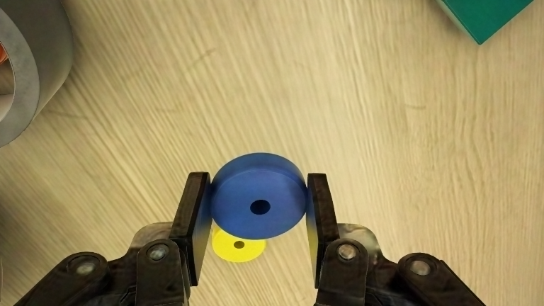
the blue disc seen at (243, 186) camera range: 15 cm
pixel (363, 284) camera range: 11 cm
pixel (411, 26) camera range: 23 cm
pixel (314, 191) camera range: 14 cm
